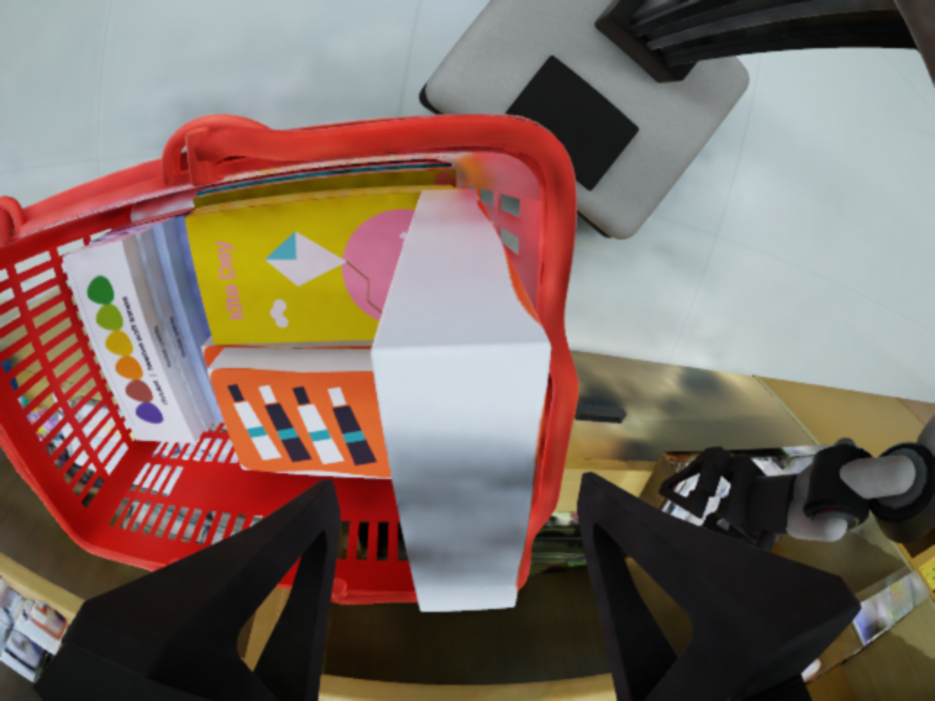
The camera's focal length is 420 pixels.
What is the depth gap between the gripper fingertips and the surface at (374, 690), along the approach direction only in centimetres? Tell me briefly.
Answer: 8.4 centimeters in the pointing direction.
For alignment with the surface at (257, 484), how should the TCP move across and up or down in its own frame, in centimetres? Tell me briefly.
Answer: It's 19.1 centimeters left and 17.7 centimeters down.
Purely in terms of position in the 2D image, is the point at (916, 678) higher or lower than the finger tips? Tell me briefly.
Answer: The point at (916, 678) is lower in the 2D image.
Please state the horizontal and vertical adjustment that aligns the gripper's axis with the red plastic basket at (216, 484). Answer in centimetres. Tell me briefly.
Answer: The gripper should go 23.8 centimeters left and 17.8 centimeters down.
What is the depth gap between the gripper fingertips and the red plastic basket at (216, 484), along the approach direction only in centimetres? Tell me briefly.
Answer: 20.1 centimeters in the pointing direction.
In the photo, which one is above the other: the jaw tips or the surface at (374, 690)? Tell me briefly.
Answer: The jaw tips appear above the surface at (374, 690) in the photo.
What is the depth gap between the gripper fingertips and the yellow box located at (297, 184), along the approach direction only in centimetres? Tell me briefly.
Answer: 23.9 centimeters in the pointing direction.
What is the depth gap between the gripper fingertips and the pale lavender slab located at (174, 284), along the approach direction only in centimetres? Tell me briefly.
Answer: 24.0 centimeters in the pointing direction.
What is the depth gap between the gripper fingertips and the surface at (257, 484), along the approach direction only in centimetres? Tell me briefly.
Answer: 20.5 centimeters in the pointing direction.
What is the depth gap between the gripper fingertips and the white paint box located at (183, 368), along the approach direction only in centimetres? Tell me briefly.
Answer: 23.3 centimeters in the pointing direction.
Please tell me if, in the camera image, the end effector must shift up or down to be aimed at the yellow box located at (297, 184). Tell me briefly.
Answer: Move up in the image.
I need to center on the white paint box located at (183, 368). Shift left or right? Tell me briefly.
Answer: I'm going with left.
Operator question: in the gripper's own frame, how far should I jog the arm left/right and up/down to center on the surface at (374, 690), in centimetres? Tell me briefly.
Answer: Go 8.6 centimeters left and 35.5 centimeters down.
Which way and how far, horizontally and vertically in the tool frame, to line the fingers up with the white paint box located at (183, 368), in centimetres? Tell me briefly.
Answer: Move 25.9 centimeters left and 6.6 centimeters down.
